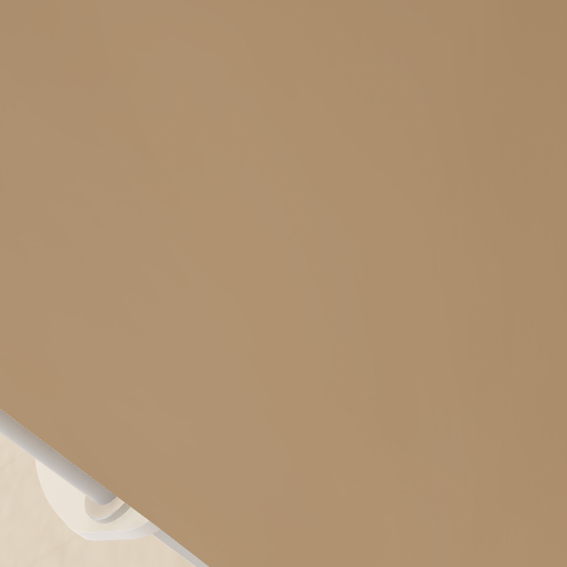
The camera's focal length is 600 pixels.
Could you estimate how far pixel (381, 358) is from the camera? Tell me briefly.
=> Maybe 31.9 cm.
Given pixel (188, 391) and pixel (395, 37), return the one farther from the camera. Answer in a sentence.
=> I think pixel (188, 391).
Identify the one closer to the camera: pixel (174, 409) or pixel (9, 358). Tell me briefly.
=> Looks like pixel (9, 358).
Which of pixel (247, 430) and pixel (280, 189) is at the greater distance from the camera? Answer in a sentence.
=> I think pixel (247, 430).
